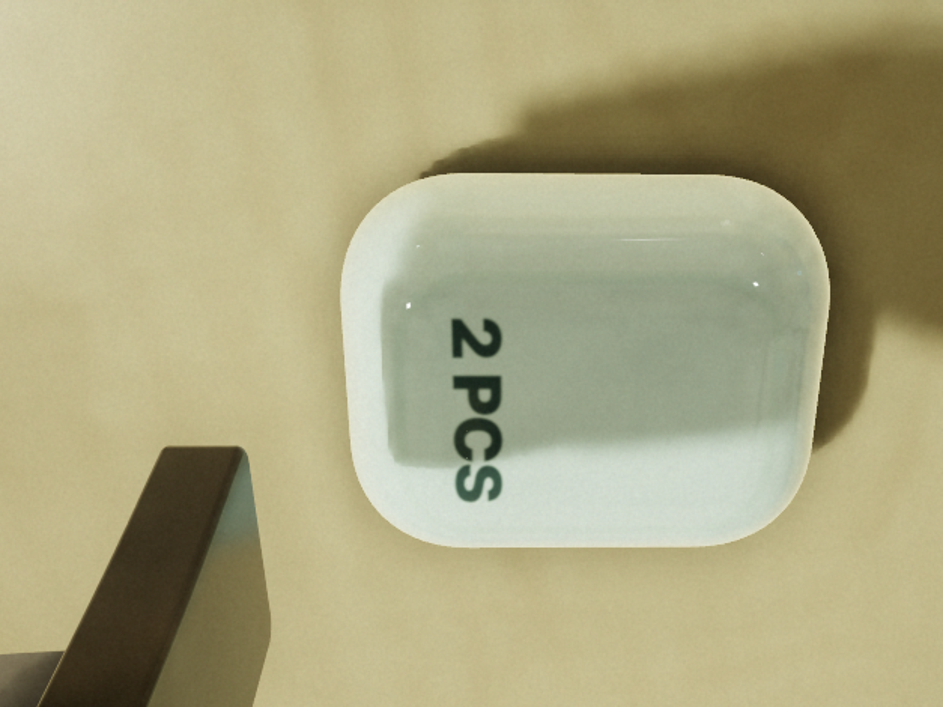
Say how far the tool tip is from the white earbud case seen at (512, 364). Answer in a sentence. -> The Euclidean distance from the gripper fingertips to the white earbud case is 2.2 cm.
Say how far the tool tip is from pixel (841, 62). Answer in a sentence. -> The Euclidean distance from the gripper fingertips to pixel (841, 62) is 5.3 cm.
